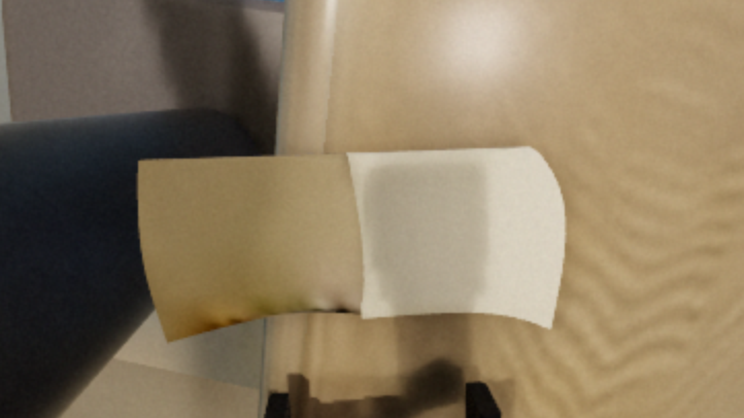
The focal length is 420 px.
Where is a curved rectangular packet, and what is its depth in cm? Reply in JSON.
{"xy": [433, 258], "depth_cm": 16.9}
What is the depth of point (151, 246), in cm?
17.3
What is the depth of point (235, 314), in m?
0.178
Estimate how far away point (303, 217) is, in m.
0.167
